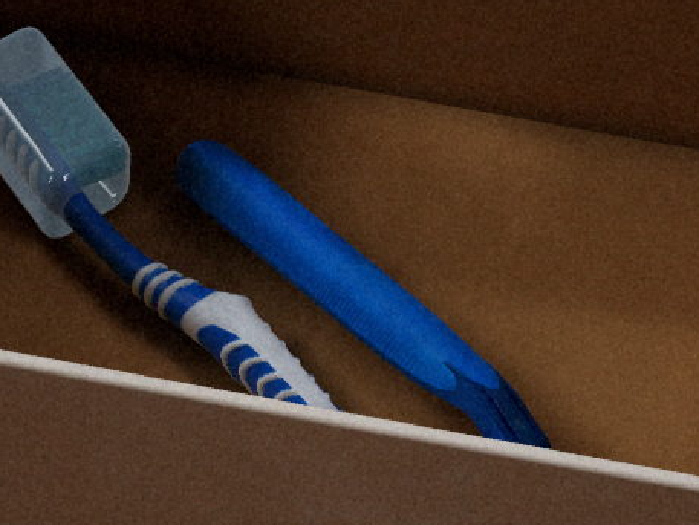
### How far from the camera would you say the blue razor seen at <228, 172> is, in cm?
67 centimetres

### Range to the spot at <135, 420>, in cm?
52 centimetres

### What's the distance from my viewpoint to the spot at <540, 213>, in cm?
69 centimetres

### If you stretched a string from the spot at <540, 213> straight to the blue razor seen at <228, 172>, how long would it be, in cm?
6 centimetres

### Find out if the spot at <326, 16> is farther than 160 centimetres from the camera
no

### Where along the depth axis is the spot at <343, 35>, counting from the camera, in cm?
71 centimetres

